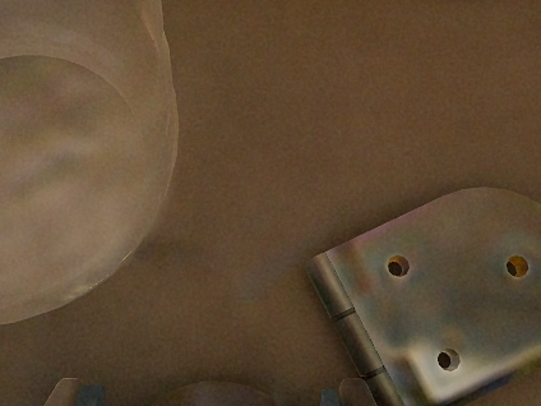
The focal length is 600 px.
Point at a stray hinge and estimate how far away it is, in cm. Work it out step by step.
Pixel: (461, 270)
Edges: (416, 208), (505, 384)
Apparent size = √((505 − 416)² + (384 − 208)²) = 197 px
True size ≈ 3.3 cm
Depth = focal length × true size / apparent size = 600 × 3.3 / 197 = 10.1 cm
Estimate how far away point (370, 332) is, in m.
0.099
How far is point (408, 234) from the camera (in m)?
0.102
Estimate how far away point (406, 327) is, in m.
0.099
